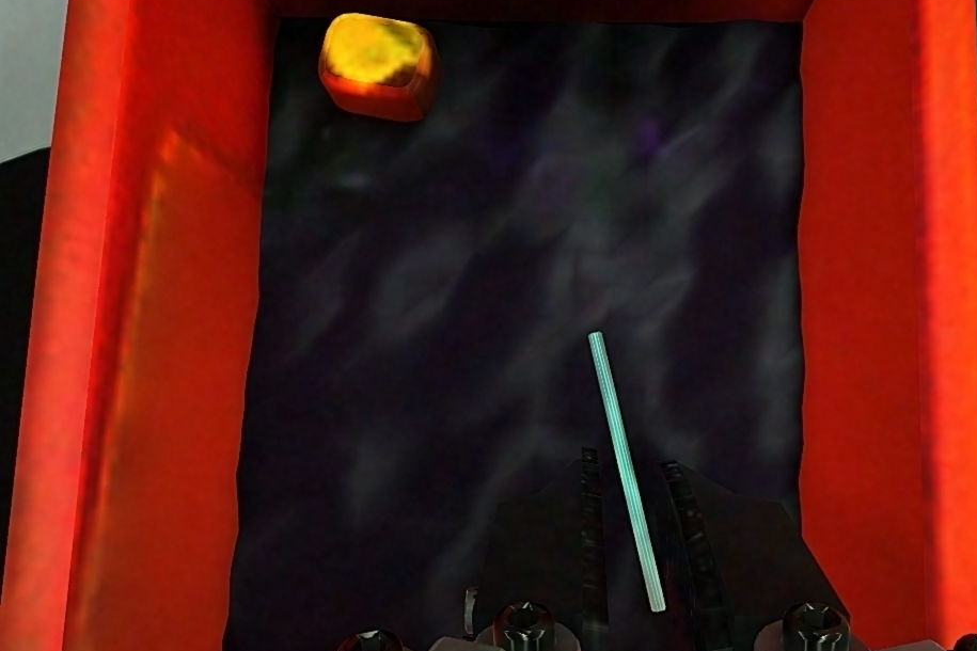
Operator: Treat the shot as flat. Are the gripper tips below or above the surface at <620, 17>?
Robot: below
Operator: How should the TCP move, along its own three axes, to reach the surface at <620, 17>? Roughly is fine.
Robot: 0.00 m to the left / 0.08 m up / 0.04 m forward
